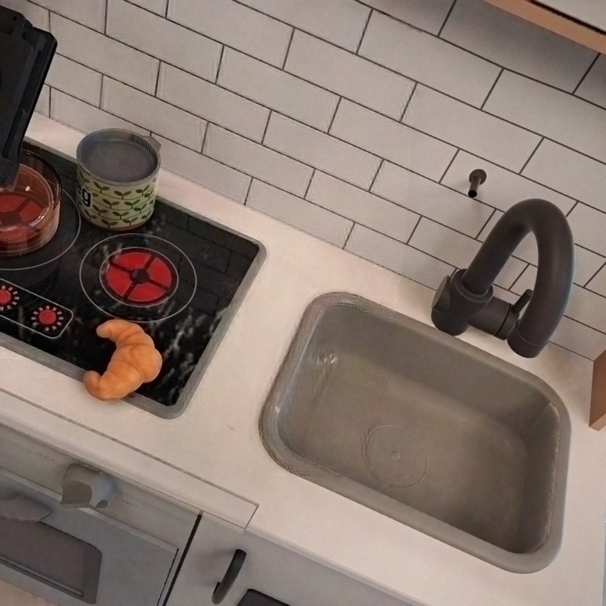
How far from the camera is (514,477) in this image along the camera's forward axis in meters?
0.631

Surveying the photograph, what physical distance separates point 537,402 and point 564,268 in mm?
193

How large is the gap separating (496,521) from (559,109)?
1.111 ft

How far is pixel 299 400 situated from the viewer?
62.7 cm

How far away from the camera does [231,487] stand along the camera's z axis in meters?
0.489

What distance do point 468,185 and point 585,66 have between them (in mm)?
126

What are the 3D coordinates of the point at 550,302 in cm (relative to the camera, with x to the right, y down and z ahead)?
(16.2, 0.0, 46.7)

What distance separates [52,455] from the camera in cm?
52.2

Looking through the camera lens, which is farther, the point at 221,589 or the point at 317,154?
the point at 317,154

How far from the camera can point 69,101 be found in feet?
2.096

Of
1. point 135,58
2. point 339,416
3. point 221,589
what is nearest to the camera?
point 221,589

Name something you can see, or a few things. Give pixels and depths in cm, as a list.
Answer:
- bread (126, 367): 49.3 cm
- tap spout (521, 337): 48.7 cm
- gray stove knob (97, 490): 50.7 cm

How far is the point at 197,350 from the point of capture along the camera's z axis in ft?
1.787

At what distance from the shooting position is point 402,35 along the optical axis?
19.55 inches

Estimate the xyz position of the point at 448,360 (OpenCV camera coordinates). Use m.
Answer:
(0.128, 0.050, 0.626)

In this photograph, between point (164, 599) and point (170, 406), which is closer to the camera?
point (170, 406)

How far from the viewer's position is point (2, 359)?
50.2cm

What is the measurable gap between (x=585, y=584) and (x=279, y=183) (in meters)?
0.399
